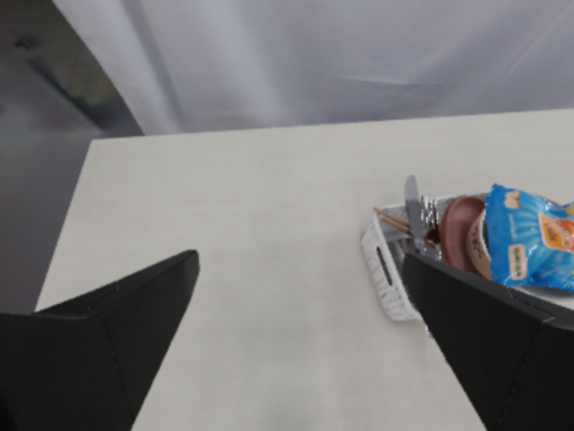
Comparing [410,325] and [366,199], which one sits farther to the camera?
[366,199]

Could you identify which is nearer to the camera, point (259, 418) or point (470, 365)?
point (470, 365)

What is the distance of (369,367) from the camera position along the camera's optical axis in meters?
0.346

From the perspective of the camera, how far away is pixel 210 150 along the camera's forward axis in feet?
1.668

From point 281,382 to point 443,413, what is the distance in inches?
7.88

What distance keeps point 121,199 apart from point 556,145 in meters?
0.844

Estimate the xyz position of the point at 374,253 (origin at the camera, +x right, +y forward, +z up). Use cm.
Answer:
(12.4, 38.0, -5.5)

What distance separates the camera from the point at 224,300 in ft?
1.236

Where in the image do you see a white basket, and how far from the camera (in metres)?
[368, 247], 0.395 metres

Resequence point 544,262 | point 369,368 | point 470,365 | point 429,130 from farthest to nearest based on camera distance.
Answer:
point 429,130
point 369,368
point 544,262
point 470,365

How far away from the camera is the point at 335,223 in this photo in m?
0.442

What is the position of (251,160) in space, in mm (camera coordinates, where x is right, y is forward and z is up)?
(-72, 499, 107)

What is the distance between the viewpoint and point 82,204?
0.442 m

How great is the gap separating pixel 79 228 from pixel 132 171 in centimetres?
13.4

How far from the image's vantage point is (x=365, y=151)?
519mm

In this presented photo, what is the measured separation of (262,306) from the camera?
375 millimetres

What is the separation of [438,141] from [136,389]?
615 mm

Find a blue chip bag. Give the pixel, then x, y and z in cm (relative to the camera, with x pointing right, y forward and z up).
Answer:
(525,243), at (24.4, 28.0, -2.8)

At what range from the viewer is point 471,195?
0.371 metres
